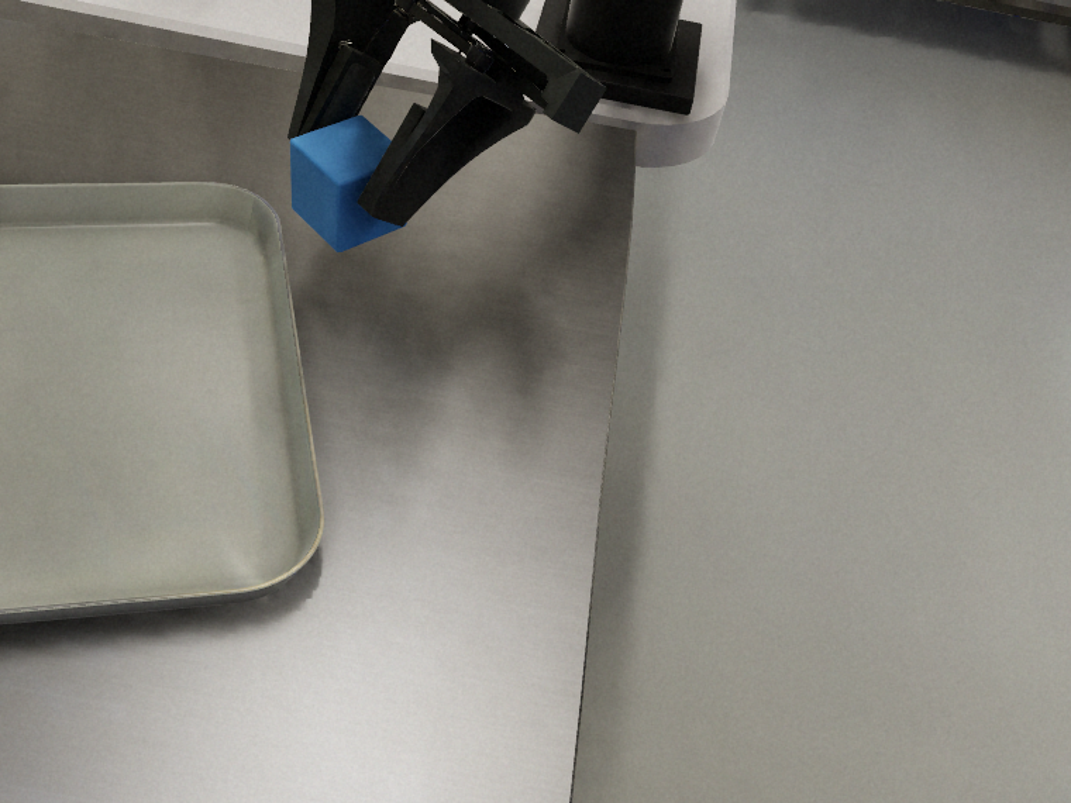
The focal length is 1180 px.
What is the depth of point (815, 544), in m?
1.569
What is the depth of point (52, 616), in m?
0.421
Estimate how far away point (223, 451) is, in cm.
48.6
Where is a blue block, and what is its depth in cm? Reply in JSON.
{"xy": [316, 168], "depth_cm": 48.5}
